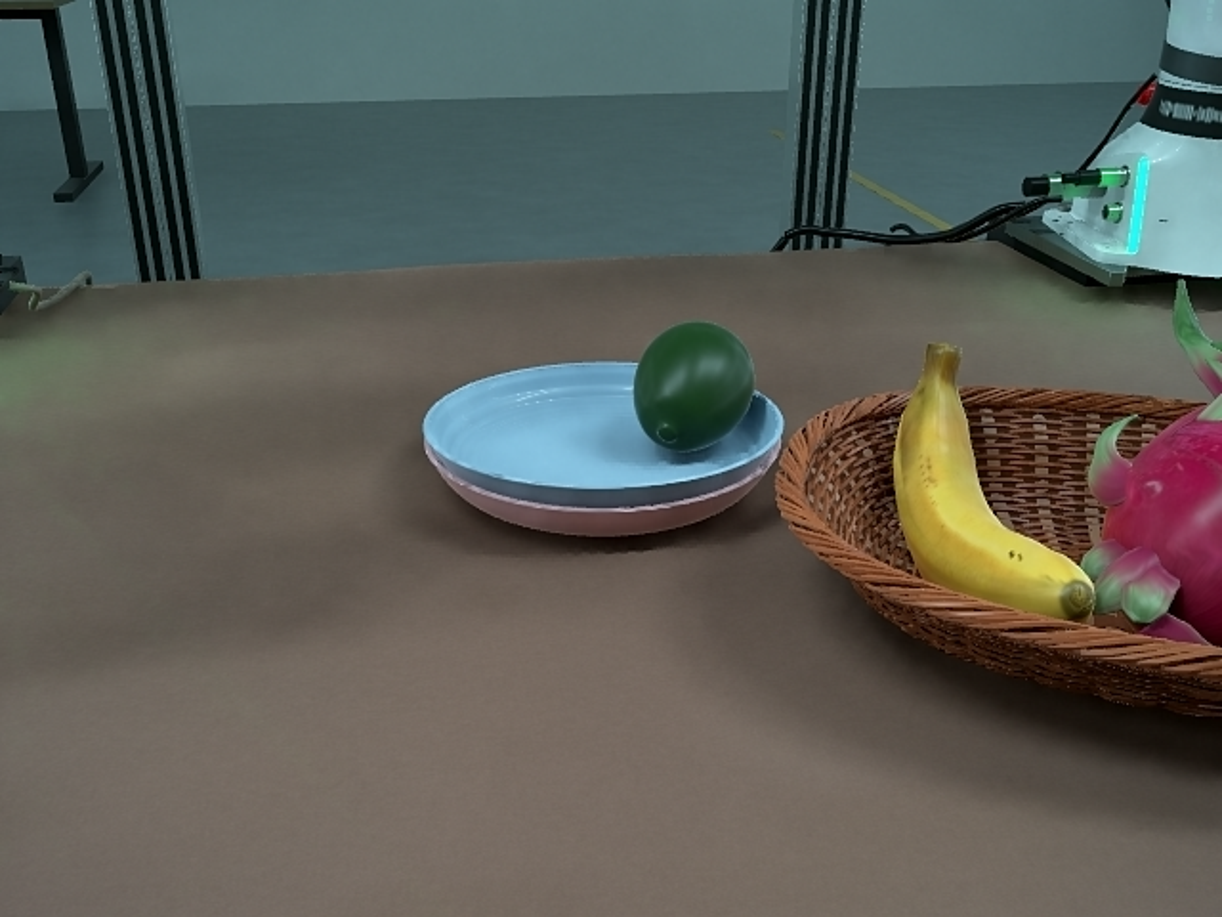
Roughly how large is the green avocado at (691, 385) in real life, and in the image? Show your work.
Actual size ≈ 7.5 cm
Edges: (645, 432), (738, 339)
Apparent size = sqrt((738 - 645)^2 + (432 - 339)^2) = 132 px
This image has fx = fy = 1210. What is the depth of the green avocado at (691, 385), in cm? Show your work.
Distance = focal length * actual size / apparent size = 1210 * 7.5 / 132 = 68.8 cm
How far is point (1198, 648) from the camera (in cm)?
41.5
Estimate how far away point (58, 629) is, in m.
0.543
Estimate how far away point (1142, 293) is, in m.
1.014
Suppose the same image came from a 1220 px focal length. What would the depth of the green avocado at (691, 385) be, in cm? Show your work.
Distance = focal length * actual size / apparent size = 1220 * 7.5 / 132 = 69.3 cm
